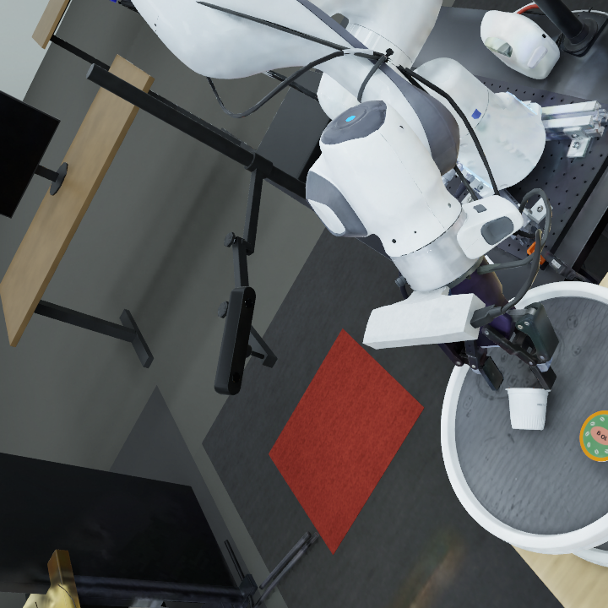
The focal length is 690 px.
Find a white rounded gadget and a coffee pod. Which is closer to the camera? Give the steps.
White rounded gadget: at (522, 40), depth ~ 128.8 cm
Coffee pod: at (523, 403), depth ~ 76.2 cm
Comparison: 76.2 < 128.8
Closer: coffee pod
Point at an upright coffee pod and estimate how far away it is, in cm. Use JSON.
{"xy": [598, 429], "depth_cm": 68.0}
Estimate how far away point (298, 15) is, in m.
0.722
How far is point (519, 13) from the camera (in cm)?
145.1
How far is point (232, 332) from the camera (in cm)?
107.6
